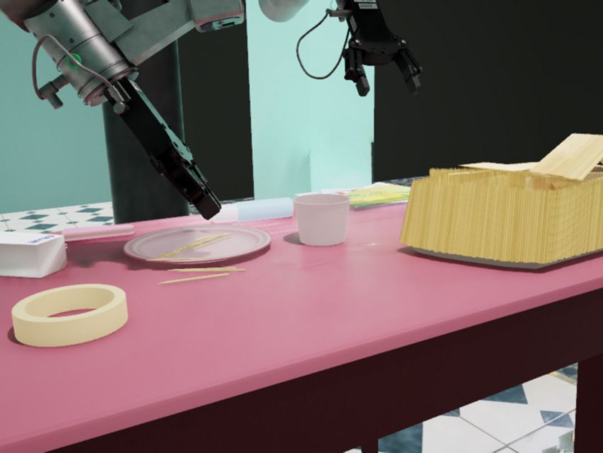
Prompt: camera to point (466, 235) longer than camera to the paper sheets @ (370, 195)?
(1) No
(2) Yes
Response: (1) No

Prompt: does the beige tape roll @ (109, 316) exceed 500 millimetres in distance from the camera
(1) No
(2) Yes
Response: (1) No

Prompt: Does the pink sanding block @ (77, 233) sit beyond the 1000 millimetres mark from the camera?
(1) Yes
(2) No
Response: (2) No

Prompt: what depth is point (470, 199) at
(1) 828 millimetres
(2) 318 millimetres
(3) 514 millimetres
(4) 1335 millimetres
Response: (3) 514 millimetres

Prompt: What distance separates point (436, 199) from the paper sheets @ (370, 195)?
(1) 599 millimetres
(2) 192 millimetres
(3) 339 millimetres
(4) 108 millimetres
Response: (3) 339 millimetres

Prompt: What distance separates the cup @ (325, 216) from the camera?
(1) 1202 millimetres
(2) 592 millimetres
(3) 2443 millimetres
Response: (2) 592 millimetres

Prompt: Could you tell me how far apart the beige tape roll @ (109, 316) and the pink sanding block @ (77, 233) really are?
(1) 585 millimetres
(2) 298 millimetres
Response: (2) 298 millimetres

